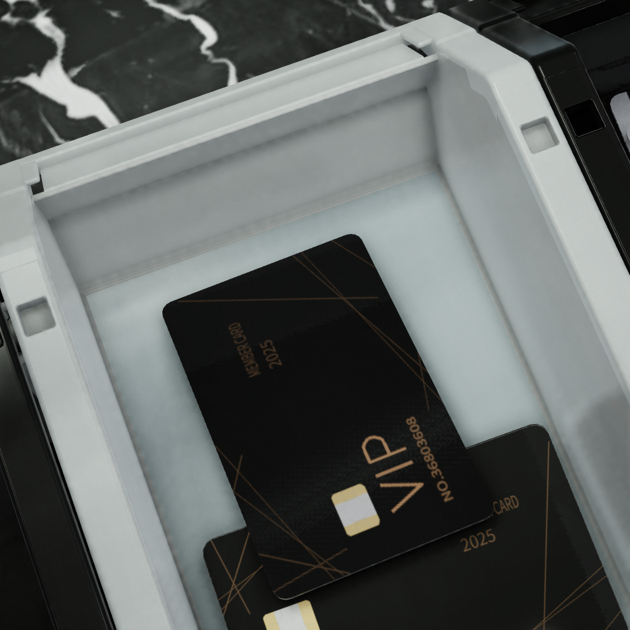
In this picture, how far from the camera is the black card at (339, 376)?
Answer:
15.2 inches from the camera.
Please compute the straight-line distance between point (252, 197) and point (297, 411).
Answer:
Around 2.3 inches.
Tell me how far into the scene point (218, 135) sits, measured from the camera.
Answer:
Estimated at 14.5 inches.
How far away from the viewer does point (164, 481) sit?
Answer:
The depth is 15.4 inches.
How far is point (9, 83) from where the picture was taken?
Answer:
Point (9, 83) sits about 16.7 inches away.
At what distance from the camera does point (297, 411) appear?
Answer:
Its depth is about 15.1 inches.
